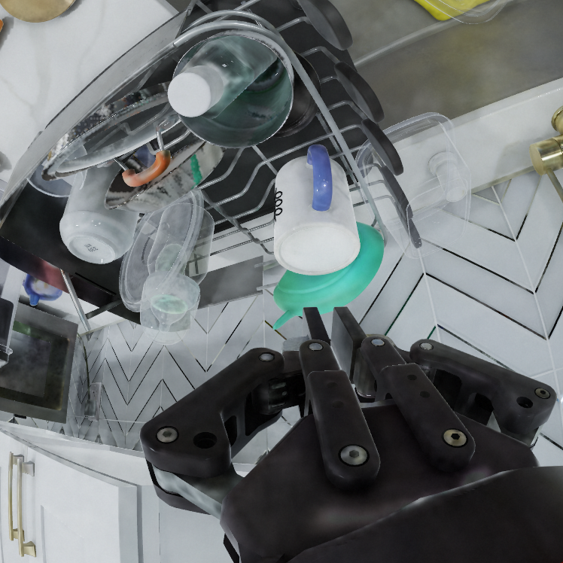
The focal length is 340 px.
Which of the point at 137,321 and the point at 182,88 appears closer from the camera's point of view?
the point at 182,88

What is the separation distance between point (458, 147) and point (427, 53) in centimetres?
18.0

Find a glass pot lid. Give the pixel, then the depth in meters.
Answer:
[112, 126], 0.178 meters

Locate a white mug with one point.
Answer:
(306, 232)

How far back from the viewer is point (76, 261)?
32.8 cm

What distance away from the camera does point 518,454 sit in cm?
6.7

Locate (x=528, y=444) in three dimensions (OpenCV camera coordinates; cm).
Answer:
(7.4, 4.9, 7.6)

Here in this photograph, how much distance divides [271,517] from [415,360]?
81 millimetres

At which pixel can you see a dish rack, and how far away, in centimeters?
(22, 205), 27.6 centimeters

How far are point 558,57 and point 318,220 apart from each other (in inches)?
17.34

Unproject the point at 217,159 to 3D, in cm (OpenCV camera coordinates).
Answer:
(-4.9, -9.3, 24.6)

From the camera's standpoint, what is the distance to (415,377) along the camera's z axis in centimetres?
9.5

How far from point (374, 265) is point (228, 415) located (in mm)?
272

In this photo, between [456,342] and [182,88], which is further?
[456,342]

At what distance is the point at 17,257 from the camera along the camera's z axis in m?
0.305

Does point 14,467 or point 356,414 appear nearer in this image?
point 356,414

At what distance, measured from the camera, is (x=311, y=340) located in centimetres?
12.6

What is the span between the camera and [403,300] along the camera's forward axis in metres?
0.491

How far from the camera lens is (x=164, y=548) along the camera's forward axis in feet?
0.779

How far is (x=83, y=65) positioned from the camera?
10.11 inches
